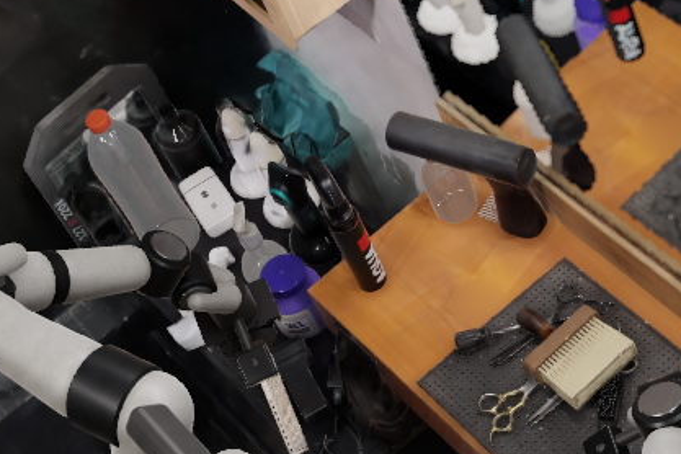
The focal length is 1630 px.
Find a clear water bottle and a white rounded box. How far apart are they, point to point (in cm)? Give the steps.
Clear water bottle: pixel (146, 204), depth ≈ 241.9 cm
White rounded box: pixel (218, 198), depth ≈ 253.7 cm
Offset across the image ≈ 10.1 cm
Depth offset = 253.7 - 241.9 = 11.8 cm
Straight-line distance = √(offset across the image² + depth offset²) = √(10.1² + 11.8²) = 15.5 cm
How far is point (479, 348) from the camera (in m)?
2.042
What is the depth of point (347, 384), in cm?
218.4
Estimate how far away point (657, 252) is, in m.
1.937
